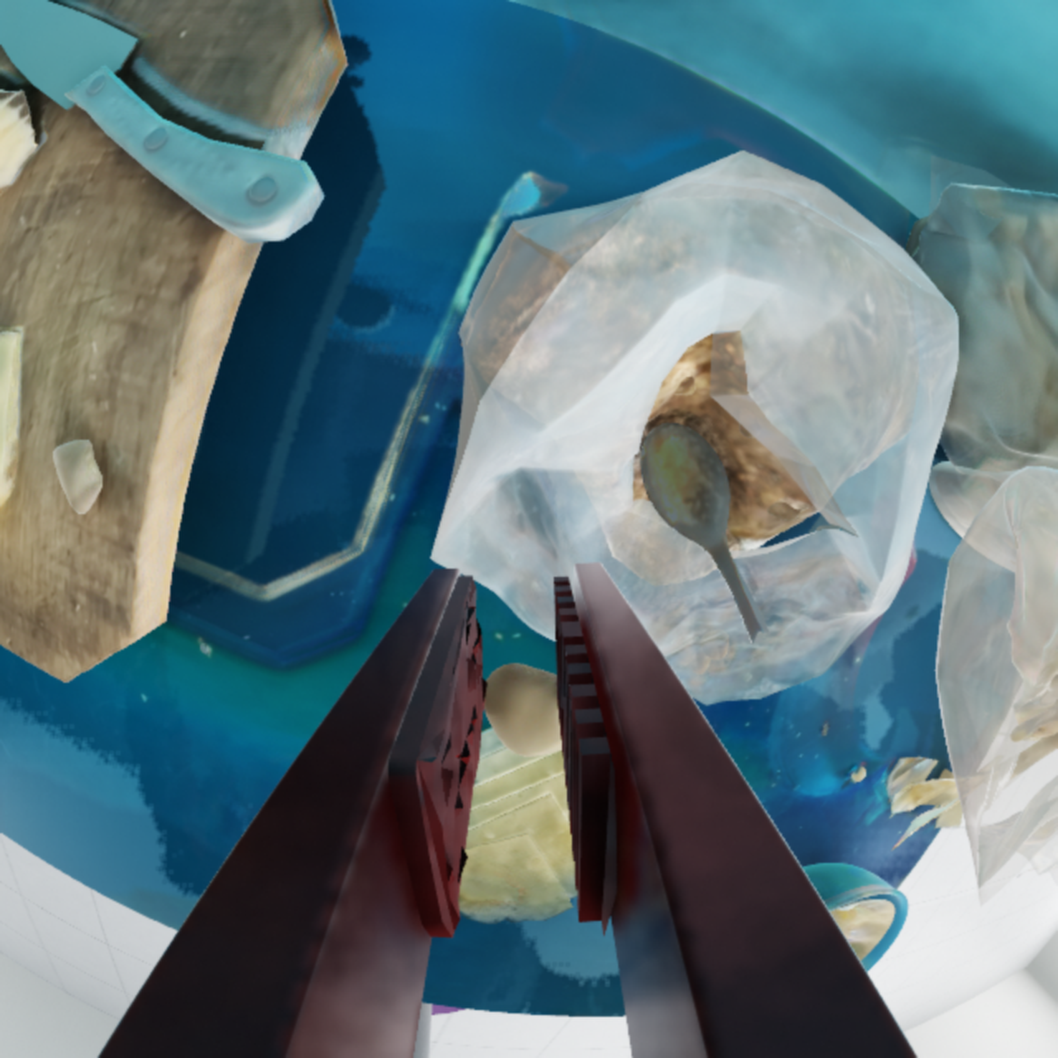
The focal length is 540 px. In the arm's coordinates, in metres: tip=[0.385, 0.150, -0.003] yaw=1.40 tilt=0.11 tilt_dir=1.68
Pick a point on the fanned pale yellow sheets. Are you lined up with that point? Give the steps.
Fanned pale yellow sheets: at (498, 895)
Where the gripper would land: (495, 540)
Error right in the image ≈ -0.010 m
Error up in the image ≈ -0.170 m
Image right, in the arm's axes = (cos(yaw), sin(yaw)) = (cos(1.40), sin(1.40)) = (0.170, 0.985)
Image up, in the arm's axes = (-sin(yaw), cos(yaw)) = (-0.985, 0.170)
Move = error right × image right + error up × image up = -0.010 × (0.170, 0.985) + (-0.170) × (-0.985, 0.170) = (0.166, -0.039) m
Target = tip + move = (0.385, 0.150) + (0.166, -0.039) = (0.551, 0.111) m
Length of the move = √(0.166² + (-0.039)²) = 0.171 m
Lined up (within 0.02 m)? 0.171 ≥ 0.02, so no
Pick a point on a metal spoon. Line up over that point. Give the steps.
Metal spoon: at (685, 463)
Where the gripper would land: (495, 540)
Error right in the image ≈ 0.064 m
Error up in the image ≈ 0.017 m
Image right, in the arm's axes = (cos(yaw), sin(yaw)) = (cos(1.40), sin(1.40)) = (0.170, 0.985)
Image up, in the arm's axes = (-sin(yaw), cos(yaw)) = (-0.985, 0.170)
Move = error right × image right + error up × image up = 0.064 × (0.170, 0.985) + 0.017 × (-0.985, 0.170) = (-0.006, 0.066) m
Target = tip + move = (0.385, 0.150) + (-0.006, 0.066) = (0.379, 0.216) m
Length of the move = √((-0.006)² + 0.066²) = 0.066 m
Lined up already (within 0.02 m)? 0.066 ≥ 0.02, so no
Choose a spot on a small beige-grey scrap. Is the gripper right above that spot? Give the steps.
Small beige-grey scrap: at (73, 460)
Where the gripper would land: (495, 540)
Error right in the image ≈ -0.104 m
Error up in the image ≈ 0.034 m
Image right, in the arm's axes = (cos(yaw), sin(yaw)) = (cos(1.40), sin(1.40)) = (0.170, 0.985)
Image up, in the arm's axes = (-sin(yaw), cos(yaw)) = (-0.985, 0.170)
Move = error right × image right + error up × image up = -0.104 × (0.170, 0.985) + 0.034 × (-0.985, 0.170) = (-0.051, -0.097) m
Target = tip + move = (0.385, 0.150) + (-0.051, -0.097) = (0.334, 0.053) m
Length of the move = √((-0.051)² + (-0.097)²) = 0.110 m
Lined up (within 0.02 m)? 0.110 ≥ 0.02, so no
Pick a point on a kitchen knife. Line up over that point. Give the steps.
Kitchen knife: at (247, 200)
Where the gripper would land: (495, 540)
Error right in the image ≈ -0.051 m
Error up in the image ≈ 0.085 m
Image right, in the arm's axes = (cos(yaw), sin(yaw)) = (cos(1.40), sin(1.40)) = (0.170, 0.985)
Image up, in the arm's axes = (-sin(yaw), cos(yaw)) = (-0.985, 0.170)
Move = error right × image right + error up × image up = -0.051 × (0.170, 0.985) + 0.085 × (-0.985, 0.170) = (-0.092, -0.036) m
Target = tip + move = (0.385, 0.150) + (-0.092, -0.036) = (0.293, 0.114) m
Length of the move = √((-0.092)² + (-0.036)²) = 0.099 m
Lined up already (within 0.02 m)? 0.099 ≥ 0.02, so no
